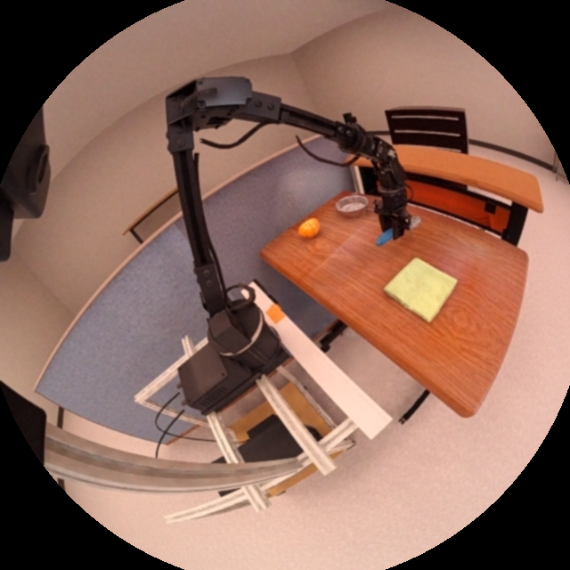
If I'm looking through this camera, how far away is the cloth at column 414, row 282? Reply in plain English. The camera depth at the cloth at column 414, row 282 is 33.2 cm.
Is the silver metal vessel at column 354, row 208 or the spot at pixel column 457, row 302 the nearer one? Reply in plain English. Between the spot at pixel column 457, row 302 and the silver metal vessel at column 354, row 208, the nearer to the camera turns out to be the spot at pixel column 457, row 302.
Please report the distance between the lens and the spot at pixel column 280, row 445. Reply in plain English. The camera is separated from the spot at pixel column 280, row 445 by 38.5 cm.
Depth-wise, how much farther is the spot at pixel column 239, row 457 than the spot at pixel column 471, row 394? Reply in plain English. The depth gap between the spot at pixel column 471, row 394 and the farther spot at pixel column 239, row 457 is 7.1 cm.
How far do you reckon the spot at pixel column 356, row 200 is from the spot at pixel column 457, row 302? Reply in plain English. Going straight from the spot at pixel column 356, row 200 to the spot at pixel column 457, row 302 covers 42.9 cm.
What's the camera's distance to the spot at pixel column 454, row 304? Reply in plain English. In this image, the depth of the spot at pixel column 454, row 304 is roughly 27.6 cm.
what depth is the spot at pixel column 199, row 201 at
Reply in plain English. The spot at pixel column 199, row 201 appears at a camera distance of 19.7 cm.
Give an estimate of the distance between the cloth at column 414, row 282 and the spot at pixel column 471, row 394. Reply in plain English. The direct distance between the cloth at column 414, row 282 and the spot at pixel column 471, row 394 works out to 22.1 cm.
